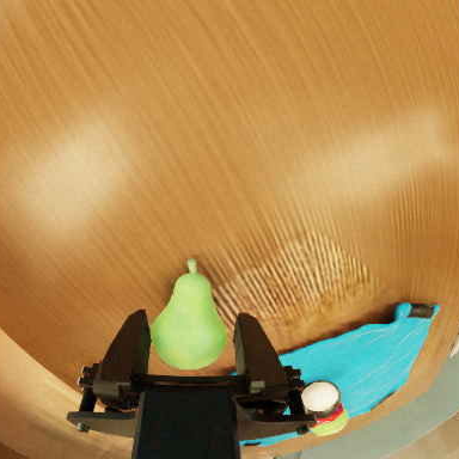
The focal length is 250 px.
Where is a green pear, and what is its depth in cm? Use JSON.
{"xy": [188, 335], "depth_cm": 11.3}
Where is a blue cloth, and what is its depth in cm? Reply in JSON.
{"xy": [389, 350], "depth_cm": 18.5}
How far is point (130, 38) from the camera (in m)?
0.09
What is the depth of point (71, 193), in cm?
11.7
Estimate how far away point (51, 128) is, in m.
0.10
